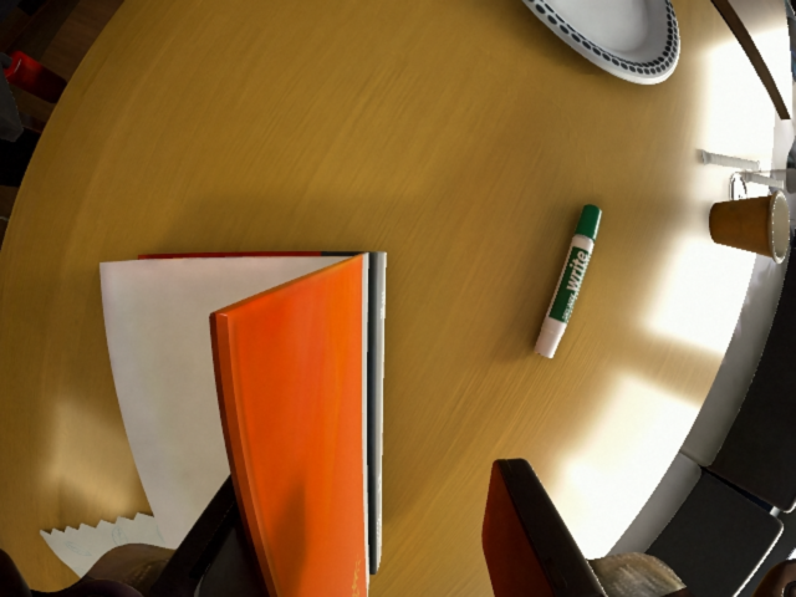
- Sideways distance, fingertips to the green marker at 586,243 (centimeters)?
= 14.5 right
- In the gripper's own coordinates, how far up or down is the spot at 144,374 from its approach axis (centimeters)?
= 1.4 down
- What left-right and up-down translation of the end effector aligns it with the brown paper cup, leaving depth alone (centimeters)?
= 37.3 right, 9.4 up
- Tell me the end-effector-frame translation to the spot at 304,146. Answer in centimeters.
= 5.7 left, 11.9 up, 16.1 forward
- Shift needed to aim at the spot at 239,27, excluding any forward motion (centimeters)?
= 10.5 left, 20.8 up
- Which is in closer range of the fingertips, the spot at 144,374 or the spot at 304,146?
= spot at 144,374
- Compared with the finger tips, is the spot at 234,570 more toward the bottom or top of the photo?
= bottom
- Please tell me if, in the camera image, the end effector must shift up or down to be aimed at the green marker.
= up
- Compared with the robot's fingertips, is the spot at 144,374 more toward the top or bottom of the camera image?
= top
